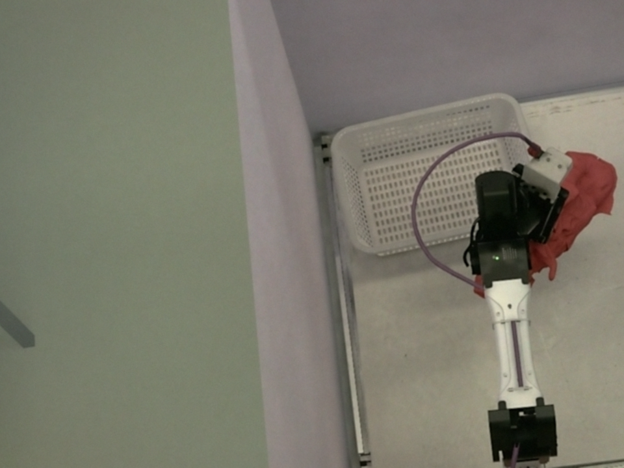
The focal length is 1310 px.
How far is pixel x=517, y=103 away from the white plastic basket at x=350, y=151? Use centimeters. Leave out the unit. 32
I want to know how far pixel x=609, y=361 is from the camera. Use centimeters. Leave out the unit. 228
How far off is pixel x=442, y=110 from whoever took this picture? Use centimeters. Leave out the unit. 242
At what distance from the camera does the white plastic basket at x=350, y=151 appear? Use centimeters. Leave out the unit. 246
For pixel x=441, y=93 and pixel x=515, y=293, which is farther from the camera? pixel x=441, y=93
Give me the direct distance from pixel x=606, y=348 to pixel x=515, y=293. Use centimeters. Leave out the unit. 54
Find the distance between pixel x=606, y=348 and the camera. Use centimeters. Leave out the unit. 229
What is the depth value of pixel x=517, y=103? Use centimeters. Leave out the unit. 240
